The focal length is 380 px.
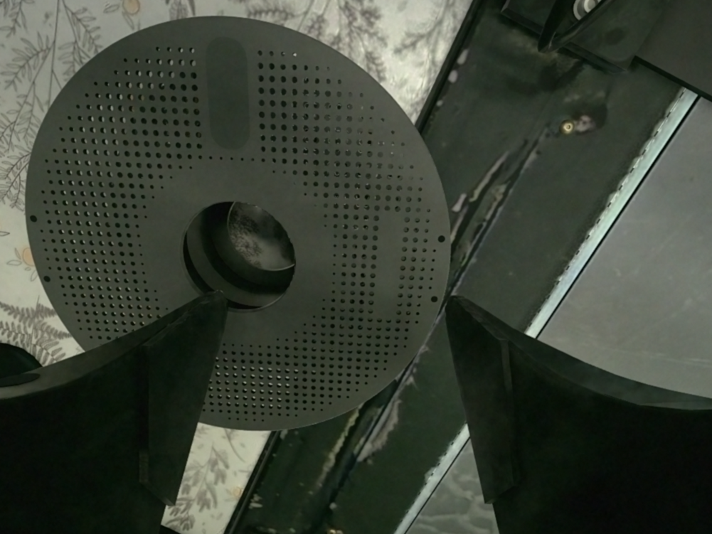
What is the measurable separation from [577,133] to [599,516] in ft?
0.69

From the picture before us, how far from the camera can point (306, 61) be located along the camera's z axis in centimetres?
15.3

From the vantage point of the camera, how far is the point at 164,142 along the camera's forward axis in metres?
0.16

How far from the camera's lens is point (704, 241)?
237 millimetres

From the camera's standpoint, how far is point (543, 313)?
255 mm

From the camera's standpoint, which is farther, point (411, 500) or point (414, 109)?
point (411, 500)

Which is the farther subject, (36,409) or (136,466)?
(136,466)

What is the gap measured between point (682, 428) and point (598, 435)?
18 mm

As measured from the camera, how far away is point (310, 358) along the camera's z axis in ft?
0.64

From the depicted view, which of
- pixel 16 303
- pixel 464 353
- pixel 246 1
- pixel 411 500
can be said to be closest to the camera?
pixel 464 353

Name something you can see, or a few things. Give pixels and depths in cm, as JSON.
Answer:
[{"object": "dark grey round spool", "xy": [257, 98], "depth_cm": 15.8}]

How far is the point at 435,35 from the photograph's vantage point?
0.684 ft

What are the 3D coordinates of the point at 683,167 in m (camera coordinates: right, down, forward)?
(0.191, -0.058, 0.223)

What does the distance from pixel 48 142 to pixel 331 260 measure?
134 mm

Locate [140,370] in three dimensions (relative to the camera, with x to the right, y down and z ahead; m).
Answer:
(-0.052, 0.025, 0.092)

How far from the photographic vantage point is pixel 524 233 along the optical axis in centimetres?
23.8

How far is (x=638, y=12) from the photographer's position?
0.19 metres

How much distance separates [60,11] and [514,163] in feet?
0.89
